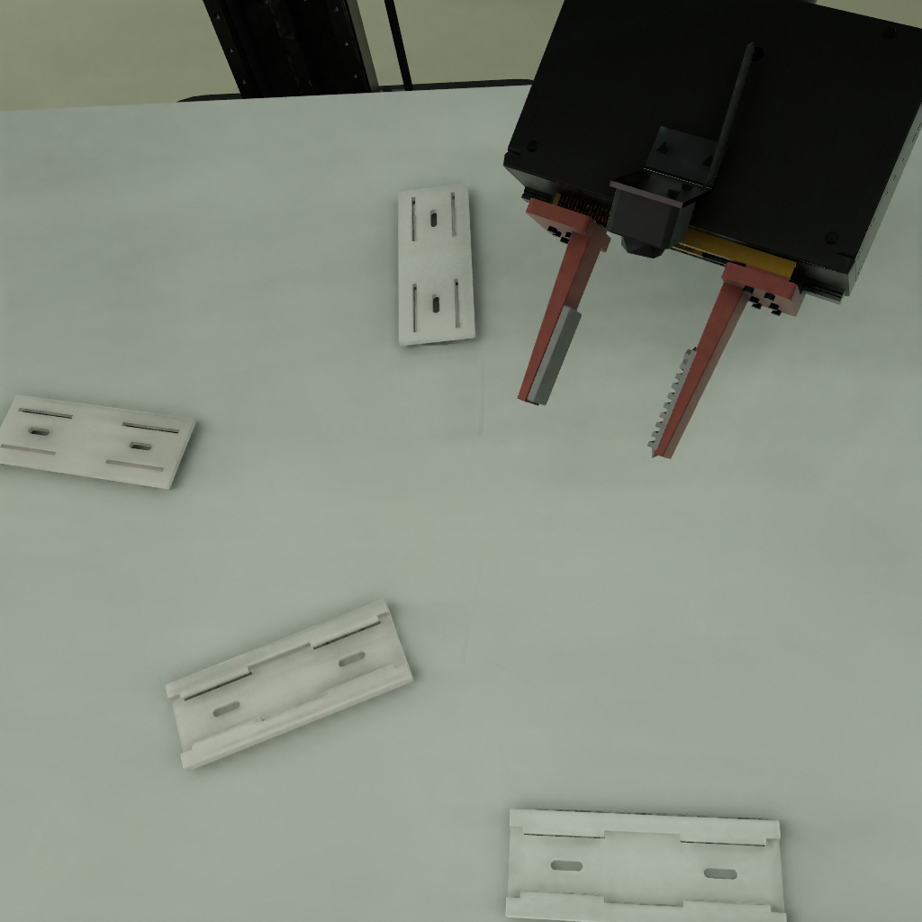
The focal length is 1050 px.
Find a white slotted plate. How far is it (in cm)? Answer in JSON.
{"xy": [306, 696], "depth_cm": 47.1}
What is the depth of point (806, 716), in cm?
44.0
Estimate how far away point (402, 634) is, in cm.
48.2
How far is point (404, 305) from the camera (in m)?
0.56
